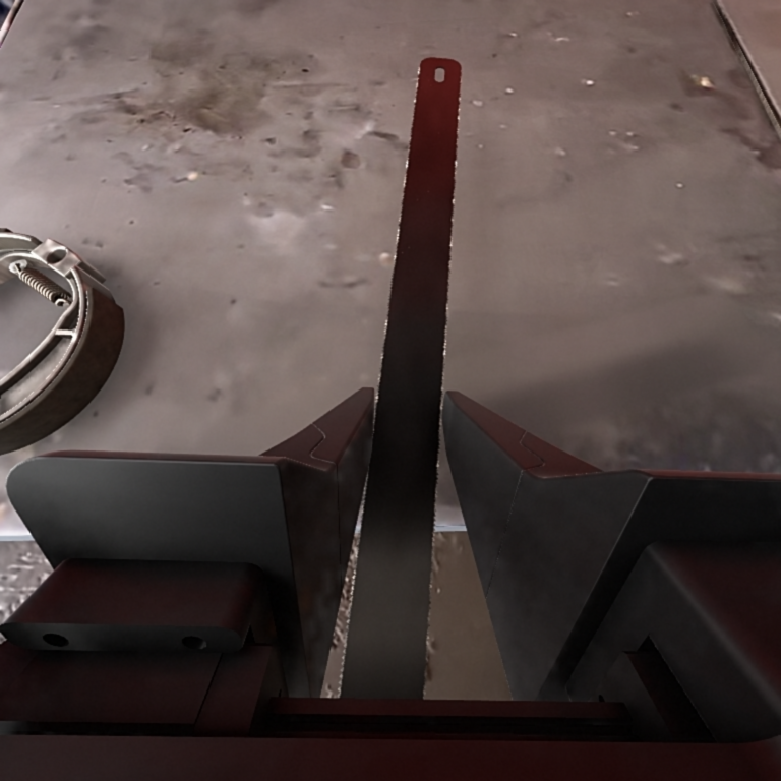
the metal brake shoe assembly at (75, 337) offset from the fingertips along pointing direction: 5 cm
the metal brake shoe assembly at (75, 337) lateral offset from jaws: Left: 15 cm
